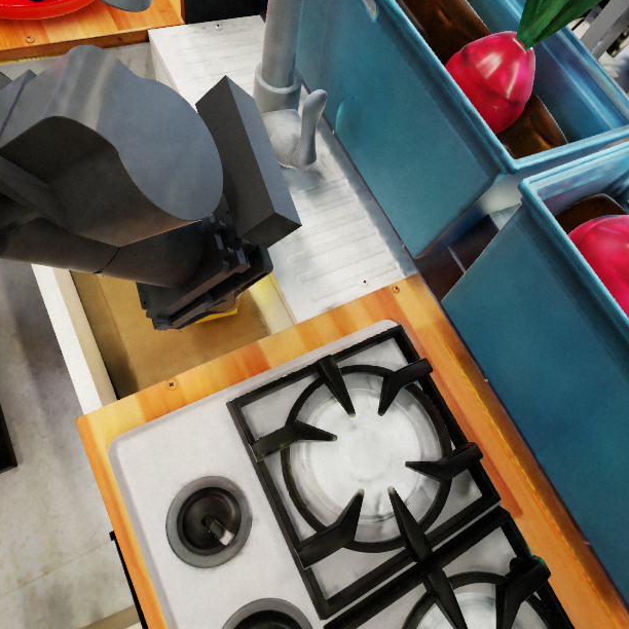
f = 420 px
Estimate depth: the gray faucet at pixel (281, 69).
11.5 inches
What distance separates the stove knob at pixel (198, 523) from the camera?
9.3 inches
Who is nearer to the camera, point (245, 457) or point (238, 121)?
point (238, 121)
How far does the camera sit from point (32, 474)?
28.9 inches
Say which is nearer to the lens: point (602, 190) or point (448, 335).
point (602, 190)
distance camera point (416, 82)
9.1 inches
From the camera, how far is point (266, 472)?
10.0 inches
